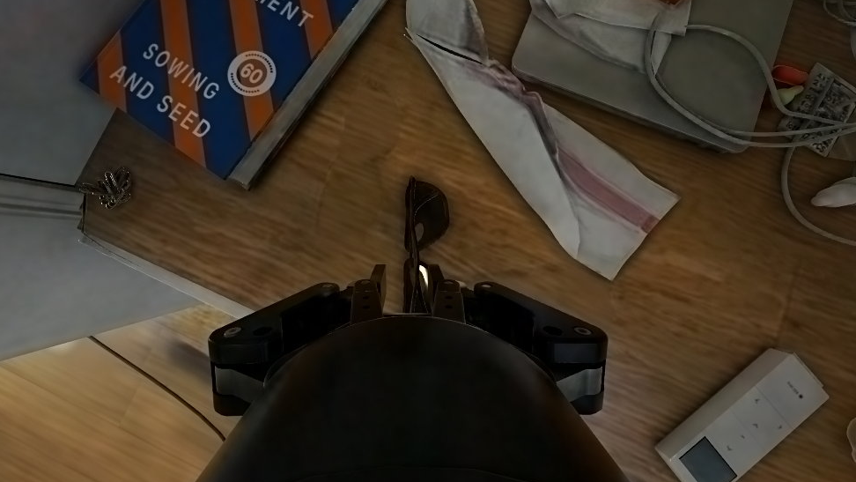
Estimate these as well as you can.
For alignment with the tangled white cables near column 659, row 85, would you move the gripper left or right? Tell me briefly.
Should be right.
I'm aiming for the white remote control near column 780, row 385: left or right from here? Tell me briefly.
Looks like right.
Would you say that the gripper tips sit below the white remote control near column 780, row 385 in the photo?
No.
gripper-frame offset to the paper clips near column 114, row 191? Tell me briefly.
Move 26.3 cm left, 6.0 cm up and 6.2 cm forward.
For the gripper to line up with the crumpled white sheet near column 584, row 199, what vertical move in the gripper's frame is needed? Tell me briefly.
Looks like 5.4 cm up.
